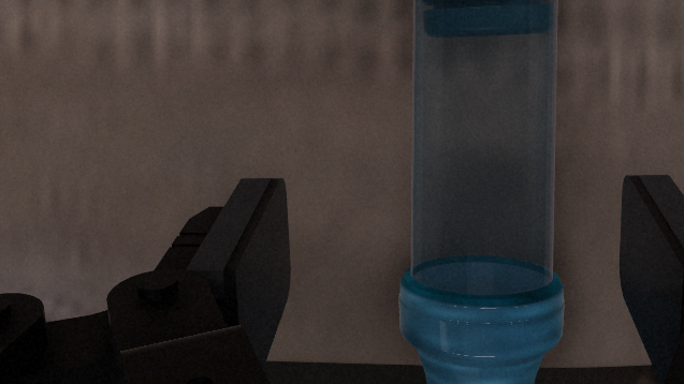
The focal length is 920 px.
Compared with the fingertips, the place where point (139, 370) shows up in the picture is lower.
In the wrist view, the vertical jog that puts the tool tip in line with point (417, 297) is 0.018 m down.
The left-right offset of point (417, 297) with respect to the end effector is 0.007 m left.
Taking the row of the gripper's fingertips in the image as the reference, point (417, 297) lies below it.
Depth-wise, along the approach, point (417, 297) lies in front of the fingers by 0.012 m.
